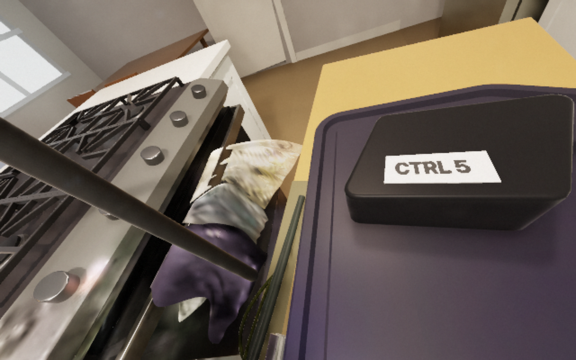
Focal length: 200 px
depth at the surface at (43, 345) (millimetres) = 275
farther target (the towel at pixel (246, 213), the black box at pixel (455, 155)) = towel
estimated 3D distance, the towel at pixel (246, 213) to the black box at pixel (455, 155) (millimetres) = 605
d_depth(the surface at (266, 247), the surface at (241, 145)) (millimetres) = 241
